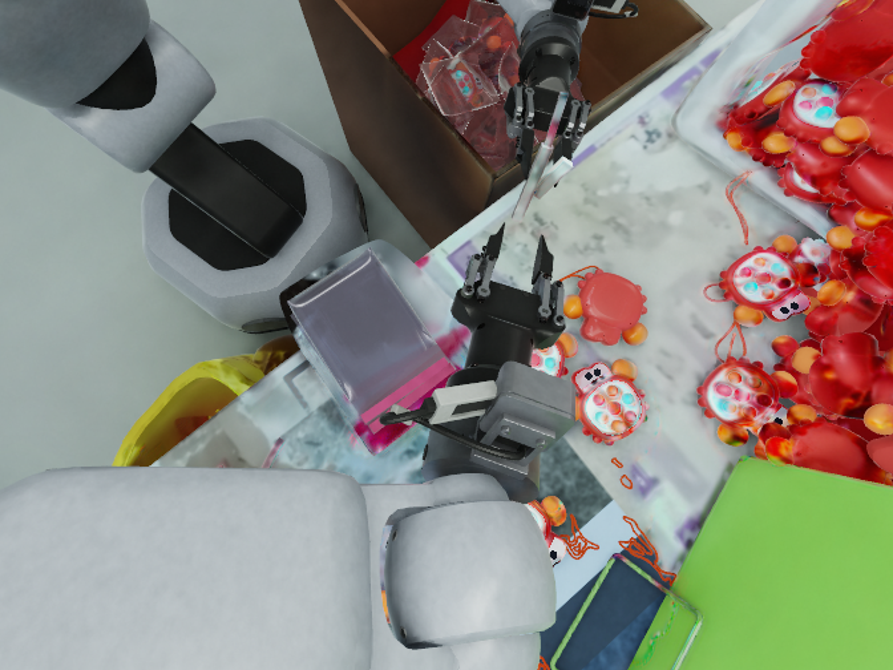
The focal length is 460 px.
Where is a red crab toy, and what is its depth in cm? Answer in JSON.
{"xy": [602, 391], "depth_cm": 58.4}
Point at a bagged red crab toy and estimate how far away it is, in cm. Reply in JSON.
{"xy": [483, 95], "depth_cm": 106.4}
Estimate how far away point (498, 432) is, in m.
0.251
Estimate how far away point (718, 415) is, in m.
0.579
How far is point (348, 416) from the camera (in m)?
0.597
